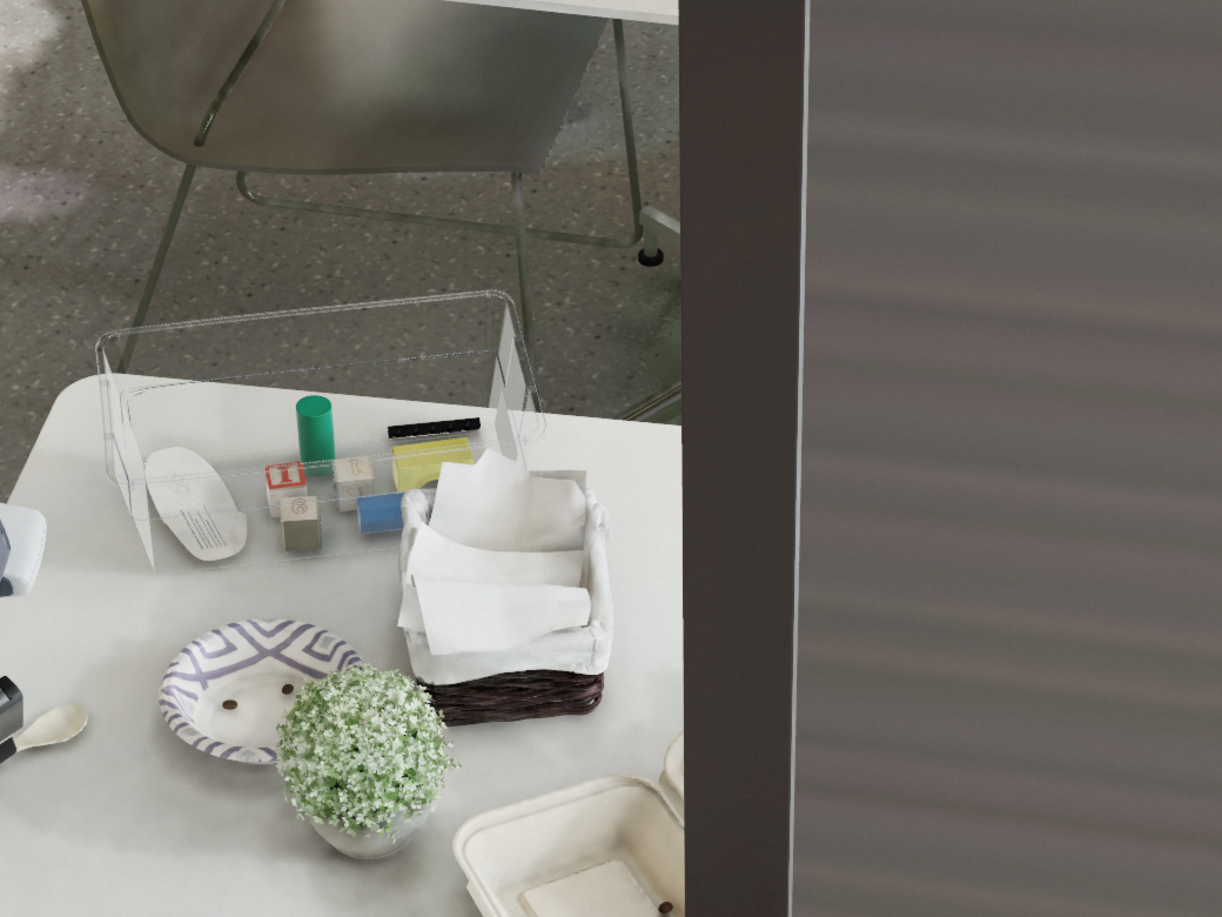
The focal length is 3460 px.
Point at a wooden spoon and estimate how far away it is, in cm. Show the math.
Pixel: (73, 720)
Edges: (21, 733), (86, 717)
Apparent span = √((86 - 21)² + (733 - 717)²) = 67 px
Physical span ≈ 4.9 cm
Depth = focal length × physical span / apparent span = 3460 × 4.9 / 67 = 253.0 cm
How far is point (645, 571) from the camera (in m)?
2.636
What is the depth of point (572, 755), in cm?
247.9
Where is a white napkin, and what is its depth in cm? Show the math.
Pixel: (485, 513)
Edges: (437, 488), (585, 521)
Apparent span = √((585 - 437)² + (521 - 488)²) = 152 px
Physical span ≈ 11.4 cm
Depth = focal length × physical span / apparent span = 3460 × 11.4 / 152 = 259.5 cm
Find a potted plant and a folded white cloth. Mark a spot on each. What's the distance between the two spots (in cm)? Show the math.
Potted plant: pixel (366, 742), depth ≈ 232.7 cm
Folded white cloth: pixel (503, 623), depth ≈ 244.9 cm
Difference across the image ≈ 11.9 cm
Depth difference = 244.9 - 232.7 = 12.2 cm
Distance = √(difference across the image² + depth difference²) = √(11.9² + 12.2²) = 17.0 cm
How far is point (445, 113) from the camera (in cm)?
371.5
